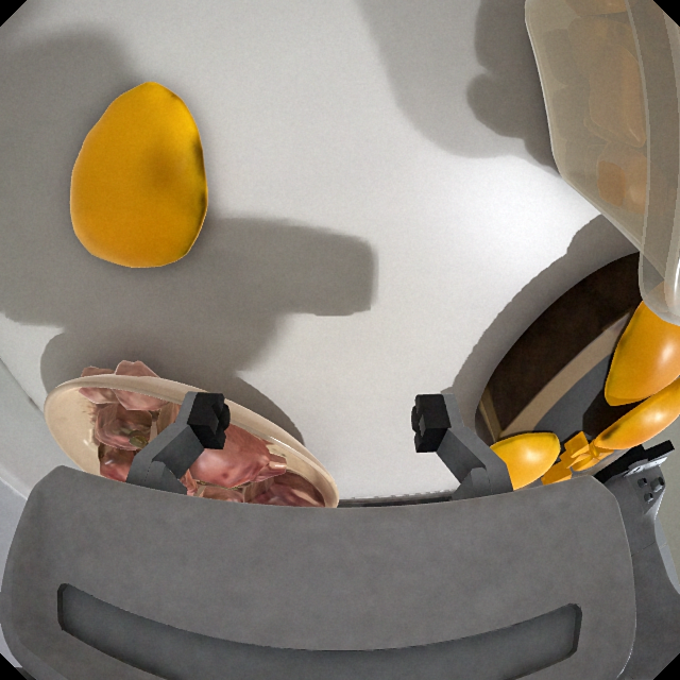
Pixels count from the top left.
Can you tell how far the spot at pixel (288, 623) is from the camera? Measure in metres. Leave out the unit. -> 0.051
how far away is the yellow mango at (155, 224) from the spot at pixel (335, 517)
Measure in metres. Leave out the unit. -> 0.124
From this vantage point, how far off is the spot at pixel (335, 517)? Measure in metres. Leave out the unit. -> 0.073
